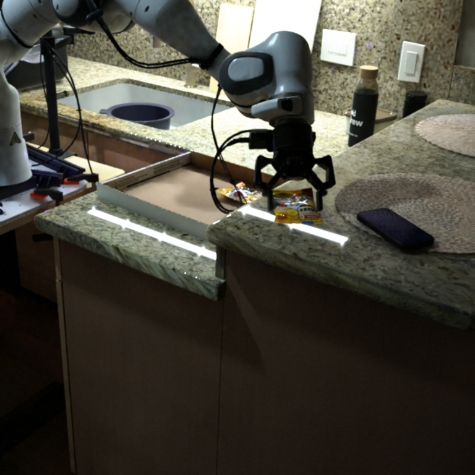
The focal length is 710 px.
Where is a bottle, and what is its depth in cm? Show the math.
Position in the image: (365, 108)
Edges: (351, 111), (375, 114)
Span in the image = √((375 − 351)² + (114 − 111)²) = 24 px
Real span ≈ 7.0 cm
Distance from the camera = focal length × real span / span in the image = 710 × 7.0 / 24 = 207.1 cm
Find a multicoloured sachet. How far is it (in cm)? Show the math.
Position in the image: (284, 201)
Edges: (272, 207), (315, 205)
Span in the image = √((315 − 272)² + (207 − 205)²) = 43 px
Real span ≈ 8.3 cm
Distance from the camera = focal length × real span / span in the image = 710 × 8.3 / 43 = 137.0 cm
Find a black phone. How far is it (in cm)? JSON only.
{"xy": [410, 233], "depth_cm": 124.3}
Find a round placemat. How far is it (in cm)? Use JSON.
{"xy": [454, 126], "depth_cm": 188.5}
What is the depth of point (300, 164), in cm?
133.0
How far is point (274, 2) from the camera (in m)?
2.34
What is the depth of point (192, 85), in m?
2.60
